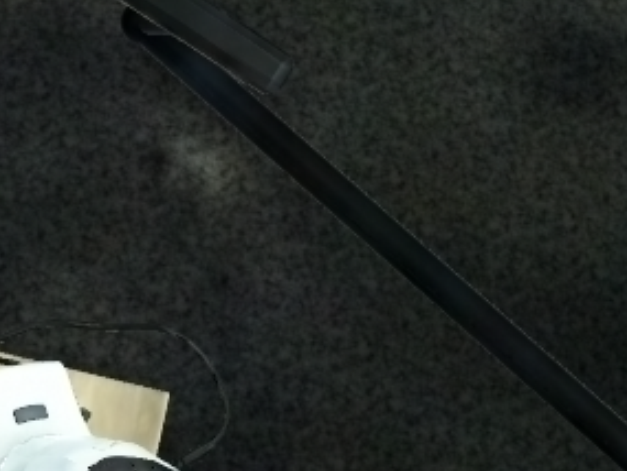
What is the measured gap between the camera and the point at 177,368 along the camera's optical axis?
2.216m

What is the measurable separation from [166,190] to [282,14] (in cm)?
33.6

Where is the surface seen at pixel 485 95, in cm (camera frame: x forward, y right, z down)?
(244.8, 25.6, -20.9)

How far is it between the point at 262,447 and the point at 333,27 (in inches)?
25.63

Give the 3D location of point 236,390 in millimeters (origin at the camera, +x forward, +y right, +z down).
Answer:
(2224, -107, 216)

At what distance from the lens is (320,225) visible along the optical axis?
2.327 m

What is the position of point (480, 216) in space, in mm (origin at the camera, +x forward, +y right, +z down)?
(2385, 244, -27)

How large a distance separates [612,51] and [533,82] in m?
0.142

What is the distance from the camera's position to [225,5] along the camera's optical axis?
240.3 centimetres

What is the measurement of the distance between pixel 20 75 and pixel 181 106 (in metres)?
0.236

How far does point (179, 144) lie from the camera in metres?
2.319

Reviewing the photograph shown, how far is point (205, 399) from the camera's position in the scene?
2211mm

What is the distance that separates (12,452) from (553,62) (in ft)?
5.536

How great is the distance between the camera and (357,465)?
7.311 feet

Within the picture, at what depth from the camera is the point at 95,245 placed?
2.246m

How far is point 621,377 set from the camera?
2.353 m

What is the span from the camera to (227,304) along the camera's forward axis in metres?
2.260
